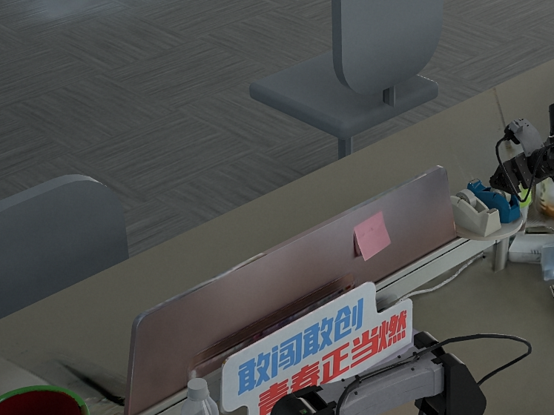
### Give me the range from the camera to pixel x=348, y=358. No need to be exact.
2.6 m

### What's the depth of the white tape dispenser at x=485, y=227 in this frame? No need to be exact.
2.8 m

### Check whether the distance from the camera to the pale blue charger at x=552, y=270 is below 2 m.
No

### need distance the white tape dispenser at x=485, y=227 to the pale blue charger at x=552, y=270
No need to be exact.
0.2 m

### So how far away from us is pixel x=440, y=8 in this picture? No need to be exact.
4.2 m

